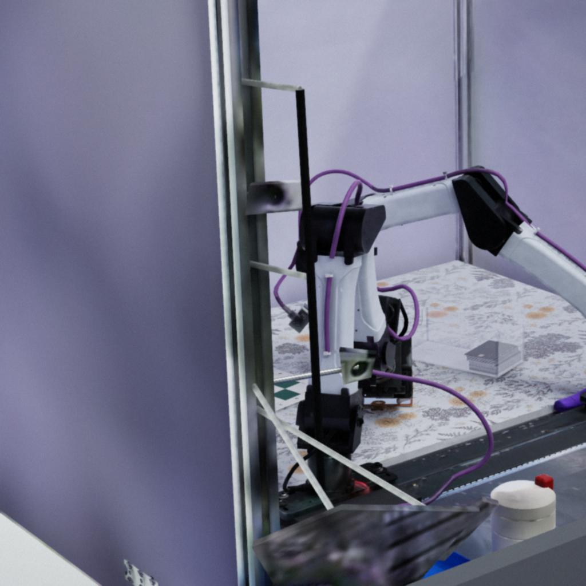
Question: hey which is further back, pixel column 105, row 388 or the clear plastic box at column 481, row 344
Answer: clear plastic box at column 481, row 344

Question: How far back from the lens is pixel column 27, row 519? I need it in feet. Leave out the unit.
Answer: 8.9

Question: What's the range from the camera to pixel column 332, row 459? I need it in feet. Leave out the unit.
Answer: 8.3

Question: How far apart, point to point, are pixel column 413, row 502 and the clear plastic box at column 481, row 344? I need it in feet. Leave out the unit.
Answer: 4.1

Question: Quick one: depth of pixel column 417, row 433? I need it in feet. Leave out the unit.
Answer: 9.3

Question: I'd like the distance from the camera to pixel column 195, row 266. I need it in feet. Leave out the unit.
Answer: 7.0

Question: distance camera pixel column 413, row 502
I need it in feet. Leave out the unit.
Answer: 6.0

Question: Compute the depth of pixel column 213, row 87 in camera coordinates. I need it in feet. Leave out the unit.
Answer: 6.5

